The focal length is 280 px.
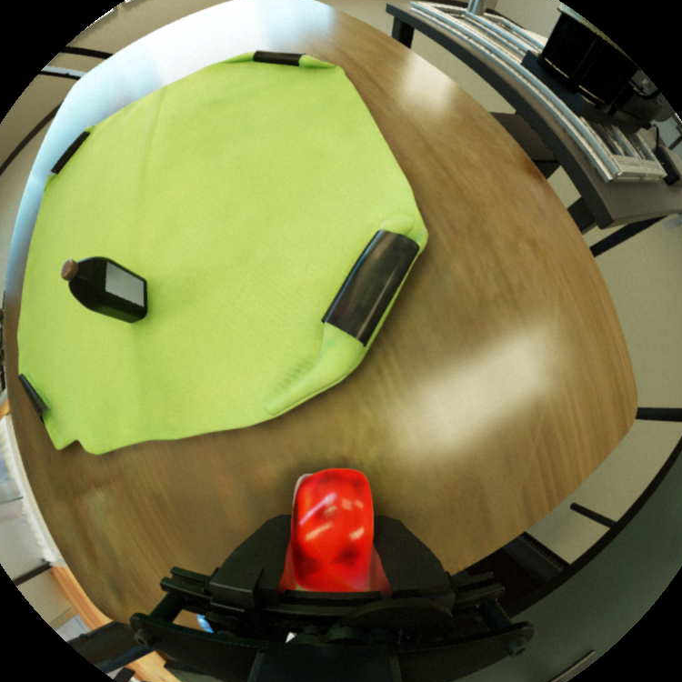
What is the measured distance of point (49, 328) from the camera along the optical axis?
11.1cm

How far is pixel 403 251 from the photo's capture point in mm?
104

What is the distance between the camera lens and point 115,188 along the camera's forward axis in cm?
12.4

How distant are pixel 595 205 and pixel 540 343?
177 mm

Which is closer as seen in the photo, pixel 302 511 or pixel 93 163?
pixel 302 511

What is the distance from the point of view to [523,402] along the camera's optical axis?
0.109 meters

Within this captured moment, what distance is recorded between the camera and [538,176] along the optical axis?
12.8 cm

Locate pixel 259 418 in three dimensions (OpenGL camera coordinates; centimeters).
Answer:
(-3.2, -3.1, -10.4)

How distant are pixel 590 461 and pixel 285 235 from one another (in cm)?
20.3

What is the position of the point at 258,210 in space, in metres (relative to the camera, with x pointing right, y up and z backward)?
(-0.039, 0.062, -0.119)

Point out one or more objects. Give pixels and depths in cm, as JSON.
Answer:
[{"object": "green cloth", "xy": [302, 270], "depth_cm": 11.4}, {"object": "black bottle", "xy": [96, 274], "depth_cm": 7.6}]

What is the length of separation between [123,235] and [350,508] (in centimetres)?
17.6

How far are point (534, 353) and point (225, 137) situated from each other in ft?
0.680

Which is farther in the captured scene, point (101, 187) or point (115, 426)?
point (101, 187)

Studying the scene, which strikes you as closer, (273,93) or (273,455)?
(273,455)

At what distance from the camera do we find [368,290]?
0.334 ft

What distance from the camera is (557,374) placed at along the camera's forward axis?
11.1 centimetres

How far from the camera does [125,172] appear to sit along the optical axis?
126 mm
